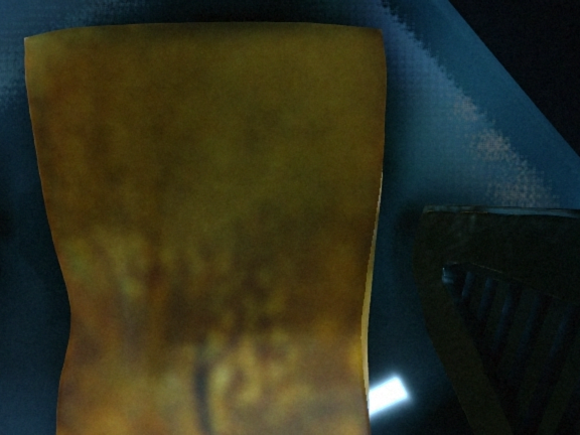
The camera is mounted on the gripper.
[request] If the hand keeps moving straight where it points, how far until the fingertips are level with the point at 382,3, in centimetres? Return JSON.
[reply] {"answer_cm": 2.0}
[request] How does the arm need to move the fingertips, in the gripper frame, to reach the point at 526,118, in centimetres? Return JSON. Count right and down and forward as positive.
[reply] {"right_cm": 6.8, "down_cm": -2.2, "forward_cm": 1.4}
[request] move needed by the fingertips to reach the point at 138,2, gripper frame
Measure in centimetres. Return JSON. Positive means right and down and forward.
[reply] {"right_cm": -1.3, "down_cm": -4.4, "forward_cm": 2.0}
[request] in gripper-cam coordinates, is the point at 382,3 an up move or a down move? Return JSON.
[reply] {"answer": "up"}
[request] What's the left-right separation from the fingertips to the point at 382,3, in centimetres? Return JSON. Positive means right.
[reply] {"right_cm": 3.6}
